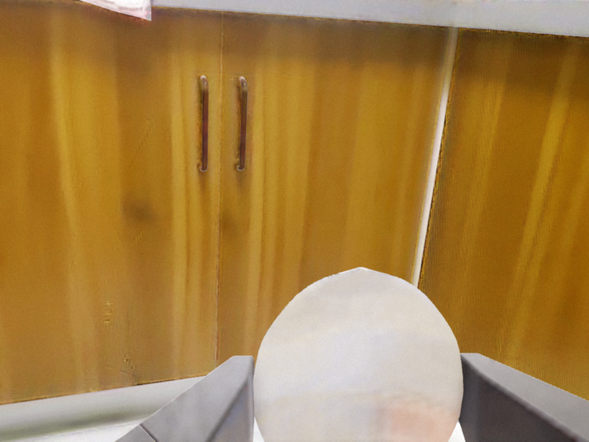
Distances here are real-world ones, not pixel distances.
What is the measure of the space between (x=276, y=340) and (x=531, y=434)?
0.141ft

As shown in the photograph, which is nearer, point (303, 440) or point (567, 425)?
point (567, 425)

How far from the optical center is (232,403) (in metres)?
0.080

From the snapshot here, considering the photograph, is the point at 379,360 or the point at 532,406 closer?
the point at 532,406

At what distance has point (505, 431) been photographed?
3.33 inches

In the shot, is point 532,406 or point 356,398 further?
point 356,398

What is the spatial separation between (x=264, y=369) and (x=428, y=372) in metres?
0.031

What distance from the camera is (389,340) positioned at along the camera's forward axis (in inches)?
4.05

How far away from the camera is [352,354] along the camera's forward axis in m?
0.106

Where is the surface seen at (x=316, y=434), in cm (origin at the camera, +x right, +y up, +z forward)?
(0.4, -4.3, 11.2)

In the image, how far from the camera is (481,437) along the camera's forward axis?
93mm

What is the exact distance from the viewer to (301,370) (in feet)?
0.347

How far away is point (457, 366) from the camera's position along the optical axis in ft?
0.325

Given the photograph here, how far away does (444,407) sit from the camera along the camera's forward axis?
0.105m

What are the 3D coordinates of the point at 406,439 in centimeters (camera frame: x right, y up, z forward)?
(2.2, -4.3, 11.0)

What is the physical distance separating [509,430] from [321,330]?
0.035 metres

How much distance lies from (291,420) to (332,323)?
23 mm

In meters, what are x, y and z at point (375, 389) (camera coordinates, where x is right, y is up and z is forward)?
(0.016, -0.033, 0.110)

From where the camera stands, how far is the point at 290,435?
0.360 ft

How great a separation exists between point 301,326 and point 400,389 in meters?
0.025

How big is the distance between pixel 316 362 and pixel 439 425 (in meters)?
0.026
